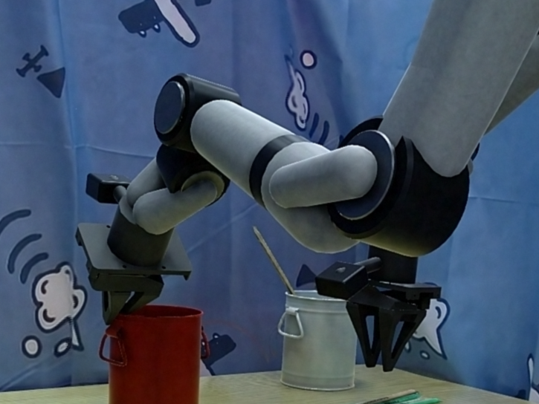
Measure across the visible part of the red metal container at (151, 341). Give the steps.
Real span ≈ 9.2 cm
Edges: (109, 367), (199, 367)
Span in pixels = 199 - 109 = 90 px
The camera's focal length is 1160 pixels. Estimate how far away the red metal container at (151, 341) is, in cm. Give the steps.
Distance from the camera = focal length × real span / span in pixels = 1160 × 9.2 / 90 = 118.6 cm
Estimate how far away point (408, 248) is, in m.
0.817
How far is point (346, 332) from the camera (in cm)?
144.8
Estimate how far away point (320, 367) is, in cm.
144.2
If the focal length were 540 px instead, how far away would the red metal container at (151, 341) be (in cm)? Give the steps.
Distance from the camera = focal length × real span / span in pixels = 540 × 9.2 / 90 = 55.2 cm
